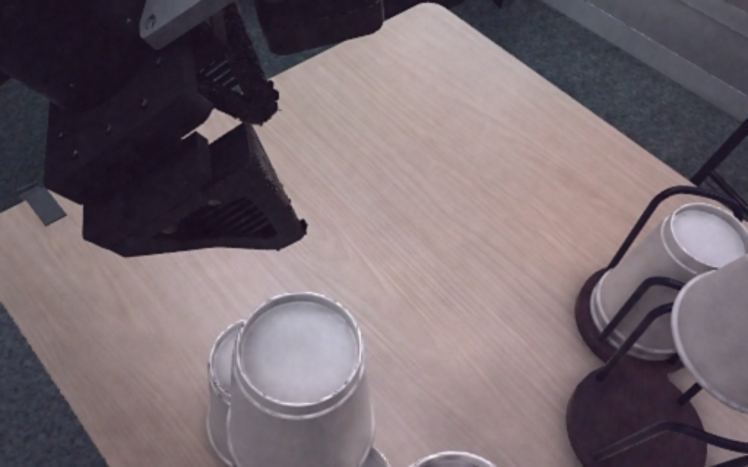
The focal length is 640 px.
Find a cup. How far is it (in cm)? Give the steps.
Pixel: (284, 400)
Edge pixels: (230, 379), (367, 379)
Size in pixels = 367 - 230 = 137 px
Physical size: about 6.4 cm
Depth = focal length * physical size / size in pixels = 640 * 6.4 / 137 = 29.9 cm
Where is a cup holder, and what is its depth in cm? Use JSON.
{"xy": [618, 428], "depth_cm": 50.3}
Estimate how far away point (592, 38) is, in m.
1.858
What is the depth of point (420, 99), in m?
0.720
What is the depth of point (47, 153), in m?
0.226
